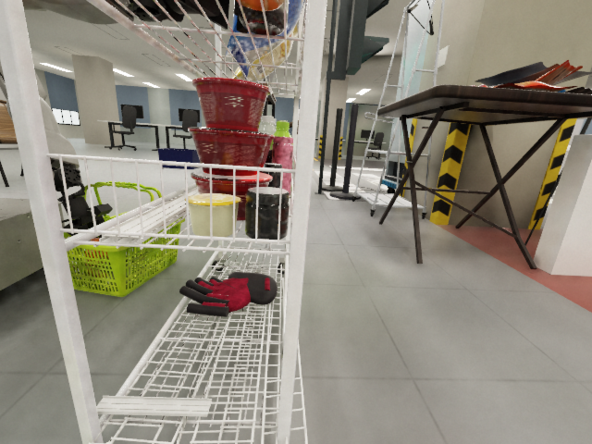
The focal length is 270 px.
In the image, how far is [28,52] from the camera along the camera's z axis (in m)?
0.234

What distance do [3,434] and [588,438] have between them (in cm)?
103.7

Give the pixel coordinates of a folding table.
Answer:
(486,107)

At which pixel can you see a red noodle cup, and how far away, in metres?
(216, 102), 0.381 metres

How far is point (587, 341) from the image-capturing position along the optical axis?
76.0 cm

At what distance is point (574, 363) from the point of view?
2.211 ft

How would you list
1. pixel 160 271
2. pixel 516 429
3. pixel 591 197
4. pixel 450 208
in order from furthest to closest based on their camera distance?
pixel 450 208
pixel 591 197
pixel 160 271
pixel 516 429

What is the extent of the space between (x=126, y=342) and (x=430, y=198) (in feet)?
6.559

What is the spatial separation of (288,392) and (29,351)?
671mm

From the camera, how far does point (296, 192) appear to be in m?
0.261

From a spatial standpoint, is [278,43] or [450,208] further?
[450,208]

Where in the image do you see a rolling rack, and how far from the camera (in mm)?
(386, 201), 2162 mm

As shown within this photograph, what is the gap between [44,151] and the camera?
0.256 metres

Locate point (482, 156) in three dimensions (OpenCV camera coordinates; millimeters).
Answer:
(1241, -433, 1768)

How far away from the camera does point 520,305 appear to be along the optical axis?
0.925 meters

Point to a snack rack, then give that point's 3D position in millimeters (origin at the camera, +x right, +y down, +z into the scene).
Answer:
[69, 337], at (-251, 128, 303)

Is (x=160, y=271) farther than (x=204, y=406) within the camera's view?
Yes

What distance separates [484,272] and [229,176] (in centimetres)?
124.1

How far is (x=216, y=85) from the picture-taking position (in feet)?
1.213

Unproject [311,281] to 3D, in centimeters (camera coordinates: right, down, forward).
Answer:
(5.8, 22.4, 100.7)

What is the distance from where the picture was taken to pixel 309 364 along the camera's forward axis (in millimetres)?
629
